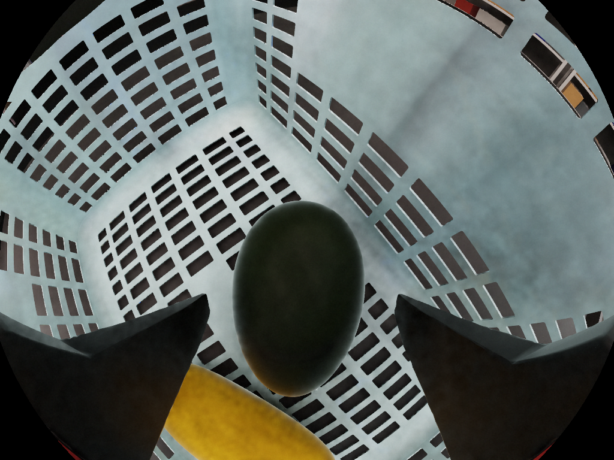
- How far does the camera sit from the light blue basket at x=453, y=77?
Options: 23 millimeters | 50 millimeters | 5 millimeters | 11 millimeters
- 50 millimeters
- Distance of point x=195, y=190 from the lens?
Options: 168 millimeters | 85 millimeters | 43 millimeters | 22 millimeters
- 168 millimeters
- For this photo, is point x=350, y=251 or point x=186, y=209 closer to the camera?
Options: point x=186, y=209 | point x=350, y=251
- point x=350, y=251
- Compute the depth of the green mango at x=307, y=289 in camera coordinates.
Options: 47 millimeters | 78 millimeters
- 78 millimeters
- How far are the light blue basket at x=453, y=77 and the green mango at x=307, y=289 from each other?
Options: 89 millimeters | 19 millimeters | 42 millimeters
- 89 millimeters
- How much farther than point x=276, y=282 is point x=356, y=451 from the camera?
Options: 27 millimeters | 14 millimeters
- 27 millimeters
